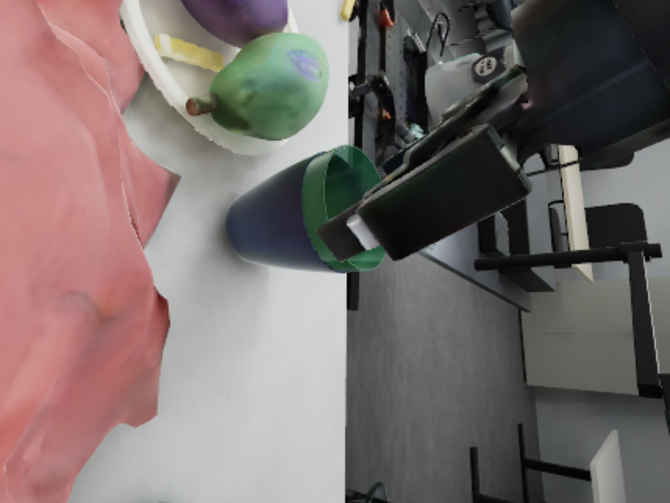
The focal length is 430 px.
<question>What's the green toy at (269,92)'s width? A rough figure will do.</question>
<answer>0.08 m</answer>
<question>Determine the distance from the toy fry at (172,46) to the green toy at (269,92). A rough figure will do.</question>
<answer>0.07 m</answer>
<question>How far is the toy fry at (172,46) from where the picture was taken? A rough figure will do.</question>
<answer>0.27 m</answer>
